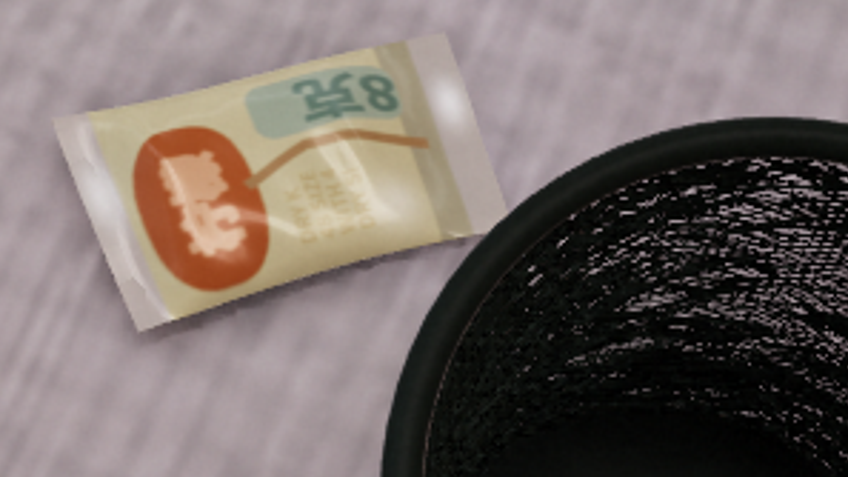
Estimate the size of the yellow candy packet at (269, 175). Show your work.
Real size: about 6.4 cm
Edges: (94, 225), (473, 117)
Size in pixels = sqrt((473 - 94)^2 + (225 - 117)^2) = 394 px
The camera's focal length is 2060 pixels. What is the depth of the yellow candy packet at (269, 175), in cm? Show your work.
Distance from the camera = focal length * real size / size in pixels = 2060 * 6.4 / 394 = 33.5 cm
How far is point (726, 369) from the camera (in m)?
0.301
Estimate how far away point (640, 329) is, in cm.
28.5
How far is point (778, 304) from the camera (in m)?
0.276
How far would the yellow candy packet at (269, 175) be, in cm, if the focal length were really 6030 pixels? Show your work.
Distance from the camera = focal length * real size / size in pixels = 6030 * 6.4 / 394 = 97.9 cm
